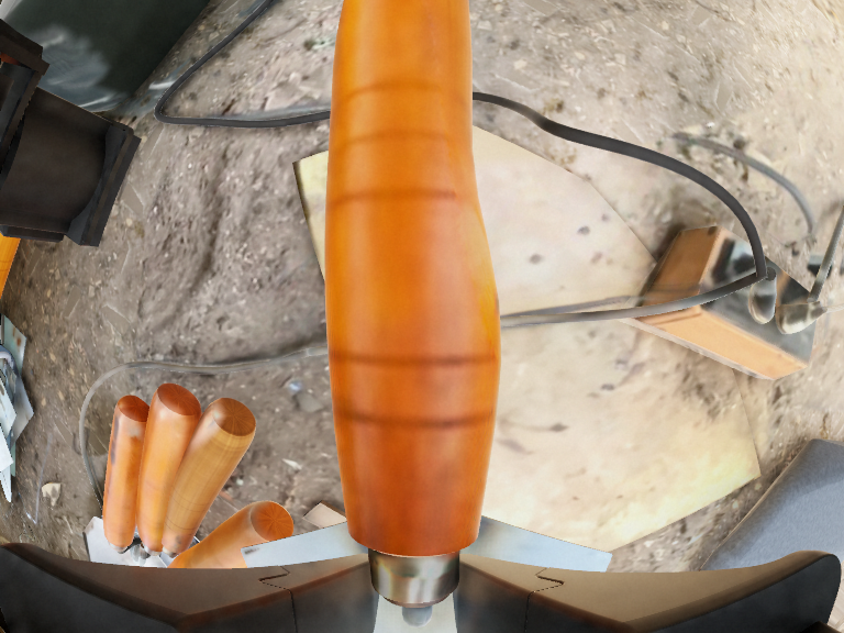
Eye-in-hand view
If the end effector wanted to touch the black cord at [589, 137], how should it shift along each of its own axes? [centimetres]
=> right: 7.1 cm, up: 14.4 cm, forward: 4.8 cm
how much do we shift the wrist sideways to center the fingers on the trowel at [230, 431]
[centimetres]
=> left: 10.0 cm
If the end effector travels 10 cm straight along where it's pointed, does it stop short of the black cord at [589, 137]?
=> no
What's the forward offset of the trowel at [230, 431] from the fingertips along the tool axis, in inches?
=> 4.1 in
